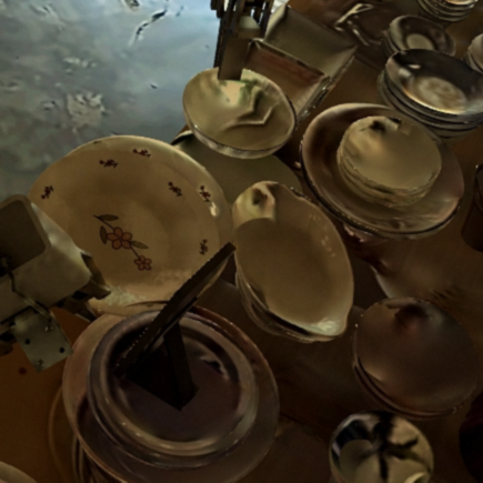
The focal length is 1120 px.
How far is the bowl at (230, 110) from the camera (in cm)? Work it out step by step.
Actual size ≈ 11.3 cm
Edge pixels: (185, 86), (289, 138)
Size in pixels = sqrt((289 - 185)^2 + (138 - 86)^2) = 116 px
Depth = focal length * actual size / size in pixels = 1120 * 11.3 / 116 = 109.1 cm
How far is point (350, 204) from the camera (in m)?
1.22
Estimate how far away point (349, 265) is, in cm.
113.4
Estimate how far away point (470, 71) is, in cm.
140.3
